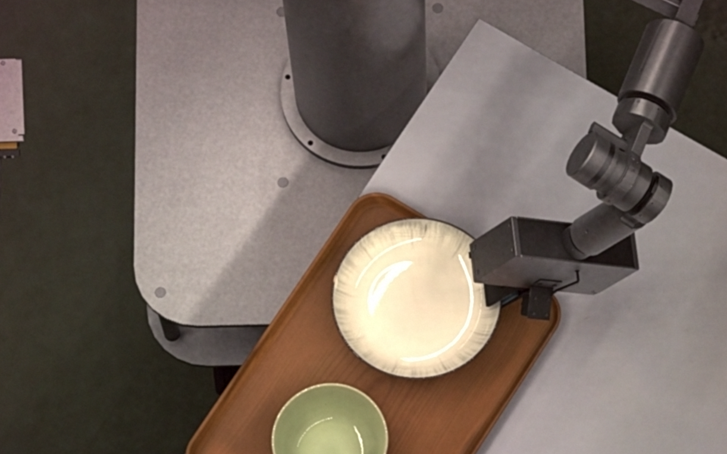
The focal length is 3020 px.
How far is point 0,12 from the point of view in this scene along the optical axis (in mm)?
4101

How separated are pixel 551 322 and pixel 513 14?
0.522 meters

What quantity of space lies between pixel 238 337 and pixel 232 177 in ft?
0.713

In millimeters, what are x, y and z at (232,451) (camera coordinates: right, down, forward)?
(-139, 239, 3212)

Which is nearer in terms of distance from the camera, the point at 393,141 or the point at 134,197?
the point at 393,141

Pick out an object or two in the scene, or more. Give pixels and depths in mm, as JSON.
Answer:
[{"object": "white plate", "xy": [422, 264], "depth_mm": 3241}]

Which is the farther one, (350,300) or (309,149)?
(309,149)

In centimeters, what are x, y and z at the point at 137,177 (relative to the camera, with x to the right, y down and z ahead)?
(-26.7, -5.8, 357.0)

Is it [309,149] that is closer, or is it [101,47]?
[309,149]

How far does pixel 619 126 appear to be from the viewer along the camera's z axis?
118.40 inches

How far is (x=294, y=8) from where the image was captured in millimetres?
3234

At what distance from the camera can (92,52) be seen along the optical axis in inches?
160.52

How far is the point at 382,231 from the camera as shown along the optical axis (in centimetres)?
323.6

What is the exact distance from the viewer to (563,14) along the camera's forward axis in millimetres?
3625

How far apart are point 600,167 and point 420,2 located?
16.46 inches

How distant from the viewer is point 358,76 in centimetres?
333.8

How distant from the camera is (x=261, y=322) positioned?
3.506 metres

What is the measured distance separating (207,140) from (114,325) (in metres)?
0.455
